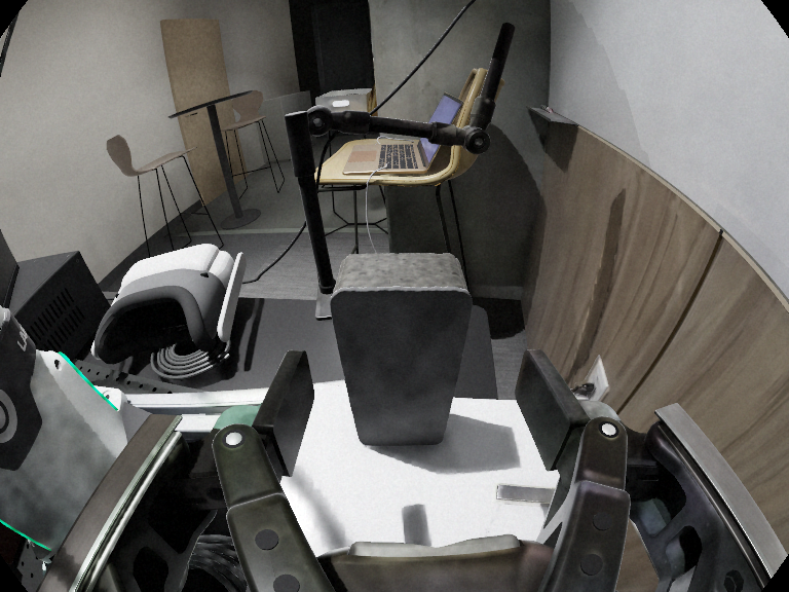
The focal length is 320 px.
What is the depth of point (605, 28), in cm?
41.3
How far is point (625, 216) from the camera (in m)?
0.49
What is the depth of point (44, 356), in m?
0.13
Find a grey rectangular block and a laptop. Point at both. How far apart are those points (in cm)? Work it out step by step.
Grey rectangular block: pixel (406, 378), depth: about 14.5 cm
Laptop: pixel (360, 161), depth: about 83.5 cm
Difference across the image: about 41.7 cm
Depth difference = 83.5 - 14.5 = 69.0 cm
Distance = sqrt(difference across the image^2 + depth difference^2) = sqrt(41.7^2 + 69.0^2) = 80.6 cm
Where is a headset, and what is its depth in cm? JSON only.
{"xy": [207, 307], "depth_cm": 30.2}
